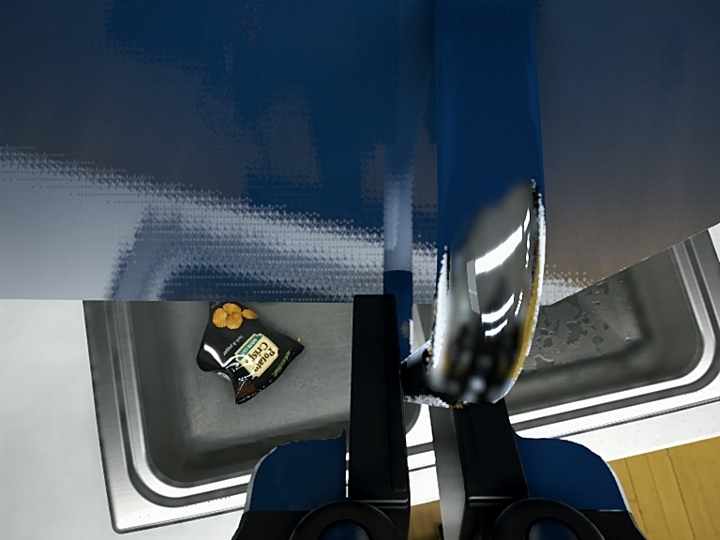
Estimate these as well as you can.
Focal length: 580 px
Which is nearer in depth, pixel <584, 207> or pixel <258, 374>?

pixel <584, 207>

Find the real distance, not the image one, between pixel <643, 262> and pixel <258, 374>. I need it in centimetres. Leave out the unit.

58.5

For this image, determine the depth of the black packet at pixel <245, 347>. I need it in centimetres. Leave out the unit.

83.3

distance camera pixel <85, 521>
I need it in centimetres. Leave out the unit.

71.3

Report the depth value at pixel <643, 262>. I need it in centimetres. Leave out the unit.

85.7

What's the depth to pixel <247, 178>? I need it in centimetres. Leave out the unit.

8.1

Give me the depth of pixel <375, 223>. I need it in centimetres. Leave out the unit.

10.2

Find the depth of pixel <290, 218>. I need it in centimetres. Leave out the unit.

10.0

